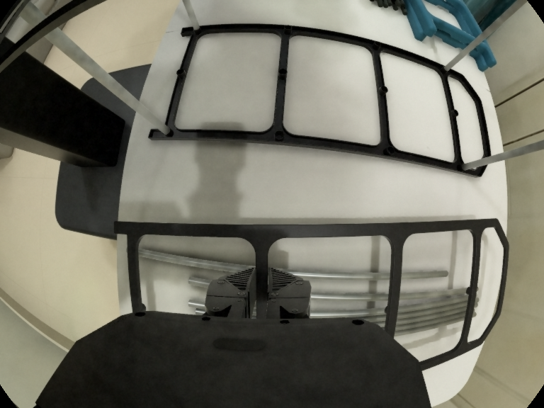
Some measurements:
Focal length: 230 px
[request] Compute the norm of the vector from the silver metal rod at <426, 323> to the surface at <346, 63>.
[A] 0.185 m [B] 0.366 m
[reply] [B] 0.366 m
[request] In terms of distance from the camera, does the silver metal rod at <426, 323> exceed the surface at <356, 13>?
[A] No [B] Yes
[reply] [A] No
[request] Camera-to-surface at <346, 63> range?
[A] 0.250 m [B] 0.079 m [C] 0.141 m [D] 0.446 m
[reply] [A] 0.250 m
[request] Along the viewing direction, how far away is the surface at <350, 287>?
[A] 0.419 m [B] 0.747 m [C] 1.334 m [D] 0.234 m
[reply] [D] 0.234 m
[request] How much distance separates the camera from the surface at <353, 52>?
[A] 0.540 m [B] 0.252 m
[reply] [B] 0.252 m
[request] Along the viewing direction, how far away is the surface at <384, 32>?
[A] 0.255 m [B] 0.693 m [C] 0.421 m [D] 1.142 m
[reply] [A] 0.255 m
[request] What's the z-distance of the surface at <359, 313> from the camera?
[A] 0.332 m [B] 0.224 m [C] 0.729 m [D] 0.492 m
[reply] [B] 0.224 m
[request] Please report the distance between the lens and the surface at <452, 190>.
[A] 0.127 m [B] 0.241 m [C] 0.866 m [D] 0.457 m
[reply] [B] 0.241 m
